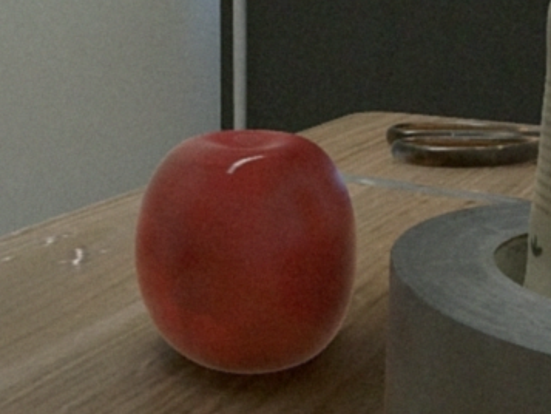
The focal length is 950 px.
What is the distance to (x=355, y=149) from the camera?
0.630 m

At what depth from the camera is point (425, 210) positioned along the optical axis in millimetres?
487

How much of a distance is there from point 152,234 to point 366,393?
0.081 m

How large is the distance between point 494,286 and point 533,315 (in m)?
0.019

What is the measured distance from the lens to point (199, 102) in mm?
2145

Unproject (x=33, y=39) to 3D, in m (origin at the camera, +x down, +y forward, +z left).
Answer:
(-0.298, 1.643, 0.430)

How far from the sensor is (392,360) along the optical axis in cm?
25.1

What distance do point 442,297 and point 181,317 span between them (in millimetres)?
89

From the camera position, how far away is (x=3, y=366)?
303 mm

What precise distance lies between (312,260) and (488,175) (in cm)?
30.5

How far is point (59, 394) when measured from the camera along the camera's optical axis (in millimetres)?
285

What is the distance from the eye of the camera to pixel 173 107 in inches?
80.94

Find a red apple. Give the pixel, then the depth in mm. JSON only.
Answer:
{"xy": [235, 243], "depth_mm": 273}

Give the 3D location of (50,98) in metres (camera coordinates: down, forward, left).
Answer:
(-0.200, 1.703, 0.413)

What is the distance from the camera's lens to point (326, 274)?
0.931 ft
